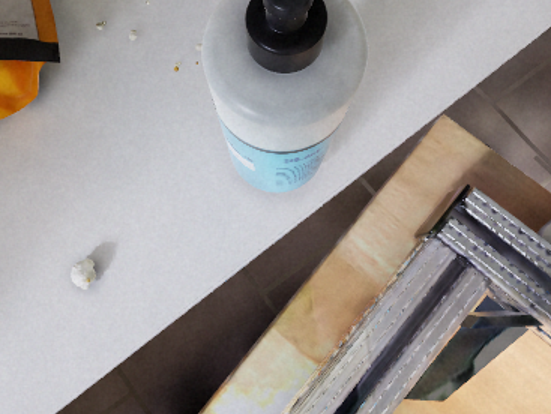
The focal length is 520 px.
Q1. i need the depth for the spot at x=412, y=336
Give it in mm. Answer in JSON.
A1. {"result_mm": 316}

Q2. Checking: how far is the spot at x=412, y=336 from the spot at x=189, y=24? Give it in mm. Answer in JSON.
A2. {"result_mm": 253}

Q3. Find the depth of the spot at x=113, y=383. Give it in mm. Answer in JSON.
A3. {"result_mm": 1061}

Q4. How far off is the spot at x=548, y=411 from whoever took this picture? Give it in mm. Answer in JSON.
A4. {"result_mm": 340}

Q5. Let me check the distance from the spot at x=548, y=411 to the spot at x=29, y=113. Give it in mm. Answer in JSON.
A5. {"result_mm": 382}

